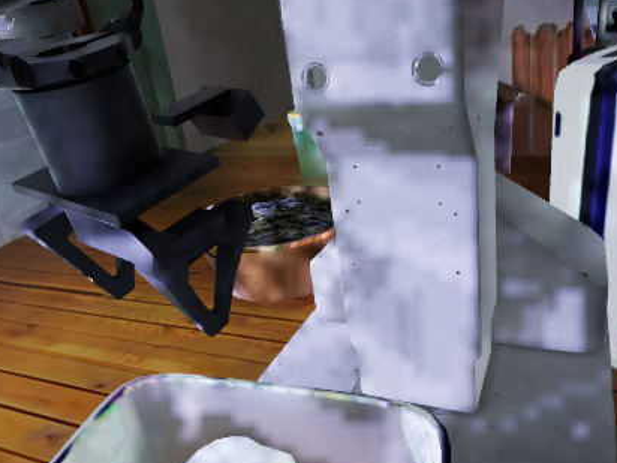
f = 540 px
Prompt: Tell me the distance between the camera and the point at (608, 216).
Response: approximately 0.925 m

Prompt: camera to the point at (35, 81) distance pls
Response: approximately 0.243 m

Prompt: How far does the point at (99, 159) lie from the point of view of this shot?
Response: approximately 0.268 m

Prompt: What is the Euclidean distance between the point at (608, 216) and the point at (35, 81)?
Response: approximately 0.938 m

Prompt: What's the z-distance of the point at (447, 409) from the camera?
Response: approximately 0.739 m

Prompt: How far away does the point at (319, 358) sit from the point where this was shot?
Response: approximately 0.886 m

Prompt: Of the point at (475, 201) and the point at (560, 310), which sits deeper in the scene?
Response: the point at (560, 310)

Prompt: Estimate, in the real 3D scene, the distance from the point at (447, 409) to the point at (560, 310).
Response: approximately 0.228 m

